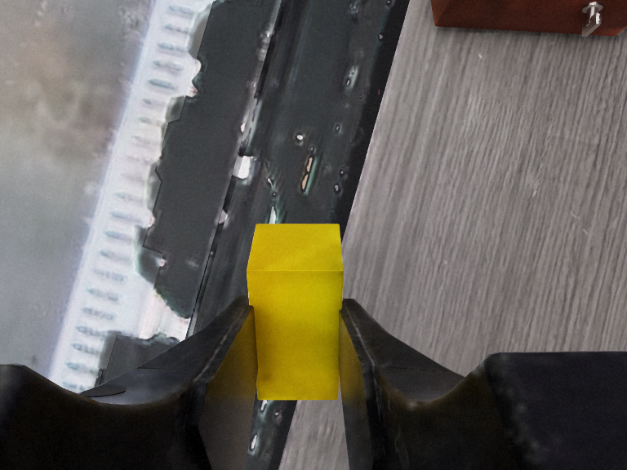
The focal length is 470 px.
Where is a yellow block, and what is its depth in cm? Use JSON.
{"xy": [299, 289], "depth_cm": 12.5}
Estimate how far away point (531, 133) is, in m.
0.257
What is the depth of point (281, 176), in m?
0.261
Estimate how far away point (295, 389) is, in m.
0.145
